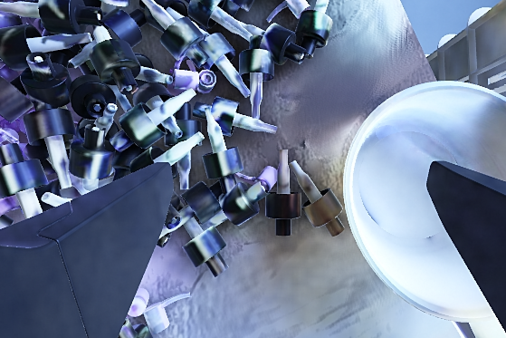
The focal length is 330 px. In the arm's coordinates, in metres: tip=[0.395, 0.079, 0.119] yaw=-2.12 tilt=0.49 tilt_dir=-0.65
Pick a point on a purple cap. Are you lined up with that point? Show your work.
Purple cap: at (271, 178)
Spot straight below the gripper: (272, 173)
Gap right in the image: about -0.002 m
Gap up in the image: about -0.005 m
Image right, in the arm's axes = (cos(yaw), sin(yaw)) = (cos(-2.12), sin(-2.12)) = (-0.522, -0.853)
Image up, in the arm's axes = (-sin(yaw), cos(yaw)) = (0.853, -0.522)
Move = gap right * image right + gap up * image up = -0.002 * (-0.522, -0.853) + (-0.005) * (0.853, -0.522) = (-0.003, 0.004) m
Goal = tip + move = (0.395, 0.079) + (-0.003, 0.004) = (0.392, 0.083) m
Length of the move = sqrt((-0.003)^2 + 0.004^2) = 0.005 m
Lined up (within 0.02 m)? 0.005 < 0.02, so yes
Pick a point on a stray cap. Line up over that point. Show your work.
Stray cap: at (156, 325)
Spot straight below the gripper: (272, 173)
Gap right in the image: about -0.094 m
Gap up in the image: about -0.122 m
Image right, in the arm's axes = (cos(yaw), sin(yaw)) = (cos(-2.12), sin(-2.12)) = (-0.522, -0.853)
Image up, in the arm's axes = (-sin(yaw), cos(yaw)) = (0.853, -0.522)
Move = gap right * image right + gap up * image up = -0.094 * (-0.522, -0.853) + (-0.122) * (0.853, -0.522) = (-0.055, 0.144) m
Goal = tip + move = (0.395, 0.079) + (-0.055, 0.144) = (0.340, 0.223) m
Length of the move = sqrt((-0.055)^2 + 0.144^2) = 0.154 m
Lined up before moving (within 0.02 m)? 0.154 >= 0.02, so no
